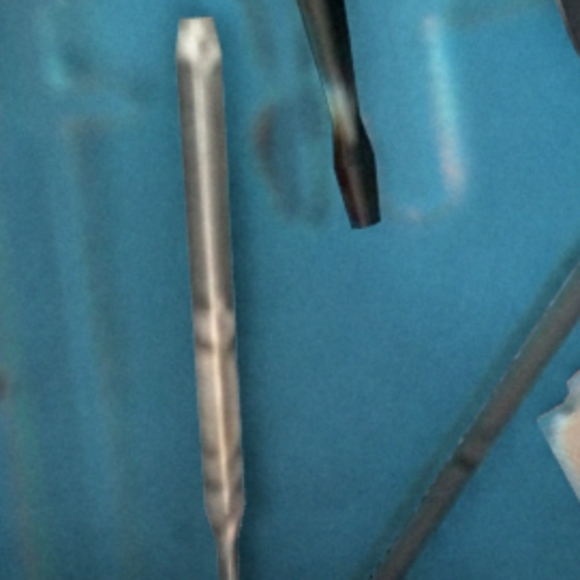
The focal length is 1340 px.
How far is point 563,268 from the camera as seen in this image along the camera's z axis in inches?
5.79

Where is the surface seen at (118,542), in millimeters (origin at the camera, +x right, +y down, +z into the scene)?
(-20, 29, 151)

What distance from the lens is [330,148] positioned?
142 mm

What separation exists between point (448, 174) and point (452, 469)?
0.107ft

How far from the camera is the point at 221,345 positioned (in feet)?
0.461

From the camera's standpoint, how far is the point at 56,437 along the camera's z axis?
147 millimetres

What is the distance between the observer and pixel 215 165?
0.446ft

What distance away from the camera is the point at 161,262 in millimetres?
144

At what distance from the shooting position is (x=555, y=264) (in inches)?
5.78

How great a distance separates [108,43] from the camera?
0.452 feet

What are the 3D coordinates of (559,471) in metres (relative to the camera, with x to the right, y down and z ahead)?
(0.030, 0.021, 0.153)

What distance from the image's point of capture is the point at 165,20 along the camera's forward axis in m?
0.138

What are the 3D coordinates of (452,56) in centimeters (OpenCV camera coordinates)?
(1.7, -2.4, 14.1)
